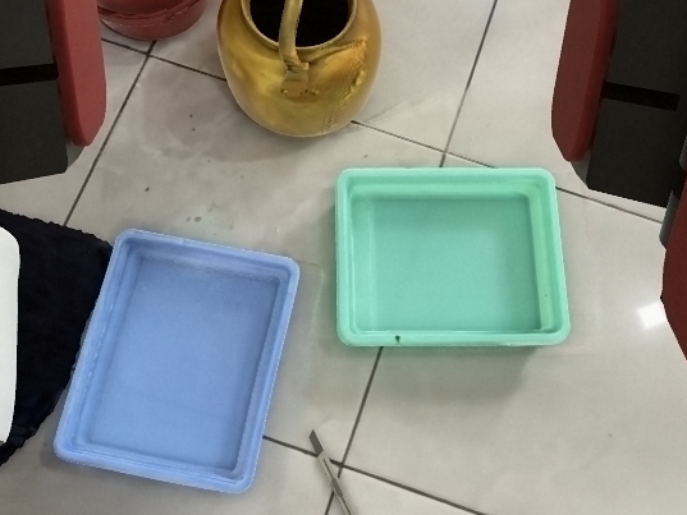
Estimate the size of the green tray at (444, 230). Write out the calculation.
Real size ≈ 26.8 cm
Edge pixels: (336, 256), (562, 256)
Size in pixels = 562 - 336 = 226 px
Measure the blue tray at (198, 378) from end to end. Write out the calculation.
Real size ≈ 26.7 cm
Edge pixels: (149, 477), (203, 242)
Size in pixels = sqrt((203 - 149)^2 + (477 - 242)^2) = 241 px
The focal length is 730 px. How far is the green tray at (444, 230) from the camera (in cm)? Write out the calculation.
Distance = focal length * real size / size in pixels = 730 * 26.8 / 226 = 86.6 cm
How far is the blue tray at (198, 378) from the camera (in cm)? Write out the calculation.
Distance = focal length * real size / size in pixels = 730 * 26.7 / 241 = 80.9 cm
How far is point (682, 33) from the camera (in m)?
0.120
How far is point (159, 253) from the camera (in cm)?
86.3
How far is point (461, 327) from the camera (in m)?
0.868
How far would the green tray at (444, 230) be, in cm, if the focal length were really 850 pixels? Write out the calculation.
Distance = focal length * real size / size in pixels = 850 * 26.8 / 226 = 100.8 cm
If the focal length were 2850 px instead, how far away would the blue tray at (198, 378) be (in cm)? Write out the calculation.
Distance = focal length * real size / size in pixels = 2850 * 26.7 / 241 = 315.7 cm
